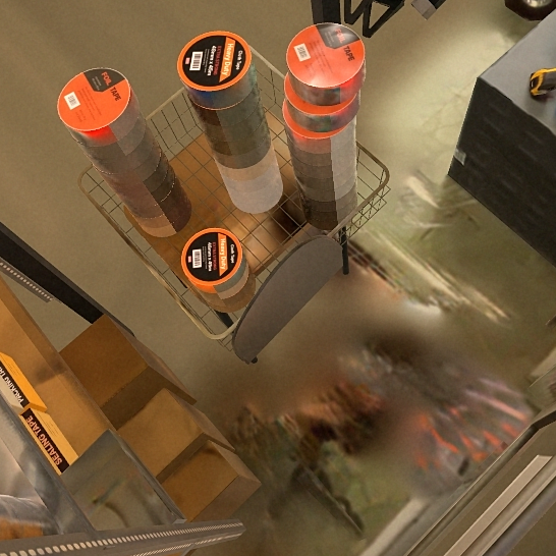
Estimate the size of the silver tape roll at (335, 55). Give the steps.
True size ≈ 13.6 cm
Edge pixels: (325, 23), (325, 105)
Size in the image = 105 - 23 = 82 px
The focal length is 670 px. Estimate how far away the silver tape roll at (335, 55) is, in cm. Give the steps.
Distance = focal length * true size / size in the image = 670 * 13.6 / 82 = 111.1 cm
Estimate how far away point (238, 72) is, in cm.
111.2
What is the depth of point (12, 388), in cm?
136.6
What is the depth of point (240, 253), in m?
1.302
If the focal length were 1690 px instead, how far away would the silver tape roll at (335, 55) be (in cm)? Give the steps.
Distance = focal length * true size / size in the image = 1690 * 13.6 / 82 = 280.3 cm
